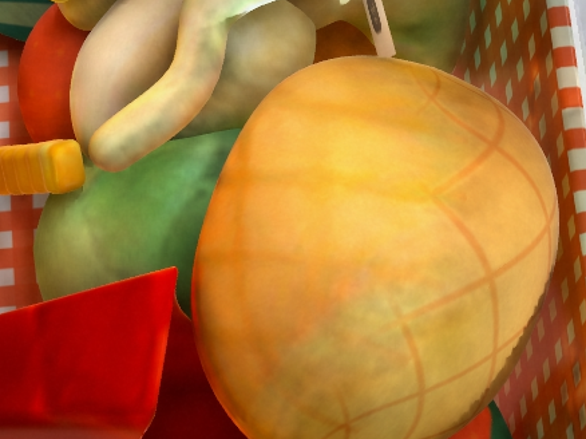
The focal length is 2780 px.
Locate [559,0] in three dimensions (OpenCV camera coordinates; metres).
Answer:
(0.063, -0.051, 0.653)

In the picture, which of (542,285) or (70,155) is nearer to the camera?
(542,285)

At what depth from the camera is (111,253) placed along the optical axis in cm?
66.5

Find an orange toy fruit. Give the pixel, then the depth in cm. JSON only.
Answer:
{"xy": [381, 356], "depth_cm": 60.4}

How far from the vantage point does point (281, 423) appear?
61.9 centimetres

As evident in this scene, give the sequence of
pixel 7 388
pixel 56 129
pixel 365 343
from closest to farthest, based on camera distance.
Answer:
pixel 365 343
pixel 7 388
pixel 56 129

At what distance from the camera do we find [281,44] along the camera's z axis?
66.4cm

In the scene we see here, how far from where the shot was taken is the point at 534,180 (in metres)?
0.618

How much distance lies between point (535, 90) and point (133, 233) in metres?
0.102

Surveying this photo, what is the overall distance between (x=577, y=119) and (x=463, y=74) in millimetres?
88

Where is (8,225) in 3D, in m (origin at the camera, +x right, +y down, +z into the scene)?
(-0.075, 0.002, 0.730)

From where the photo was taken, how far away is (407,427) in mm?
620

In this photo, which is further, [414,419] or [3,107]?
[3,107]

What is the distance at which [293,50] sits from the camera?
0.667m

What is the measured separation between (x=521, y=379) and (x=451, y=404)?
0.059 meters

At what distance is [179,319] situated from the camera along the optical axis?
2.156 feet

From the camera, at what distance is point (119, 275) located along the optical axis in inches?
26.22

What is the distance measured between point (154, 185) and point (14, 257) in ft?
0.252

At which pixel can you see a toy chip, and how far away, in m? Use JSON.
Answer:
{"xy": [16, 163], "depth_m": 0.687}
